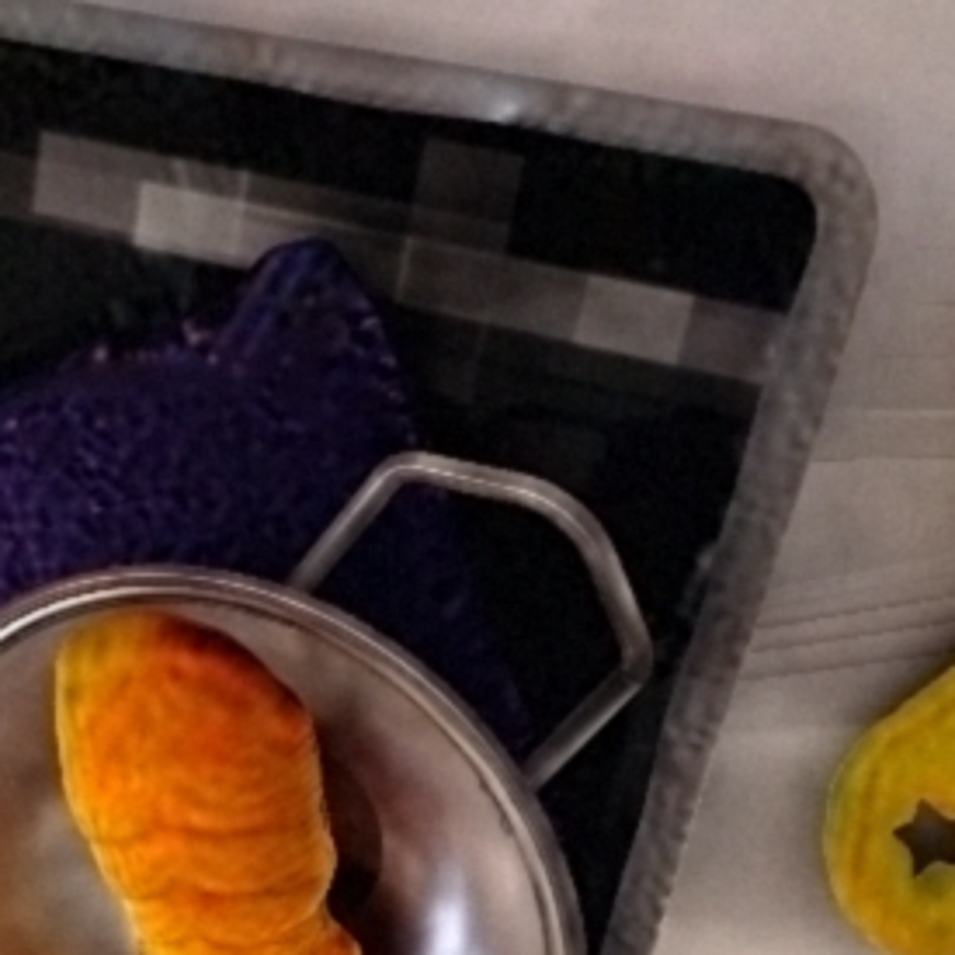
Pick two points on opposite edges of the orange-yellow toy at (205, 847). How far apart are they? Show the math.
Real size ≈ 2.7 cm
Edges: (100, 871), (329, 820)
Size in the image = √((329 - 100)² + (871 - 820)²) = 235 px
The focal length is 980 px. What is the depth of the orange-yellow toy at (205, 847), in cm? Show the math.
Distance = focal length × real size / size in the image = 980 × 2.7 / 235 = 11.3 cm
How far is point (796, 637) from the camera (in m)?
0.14
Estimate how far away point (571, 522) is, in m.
0.10
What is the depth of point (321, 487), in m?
0.14
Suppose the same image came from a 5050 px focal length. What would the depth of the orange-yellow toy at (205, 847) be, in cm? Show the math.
Distance = focal length × real size / size in the image = 5050 × 2.7 / 235 = 58.0 cm
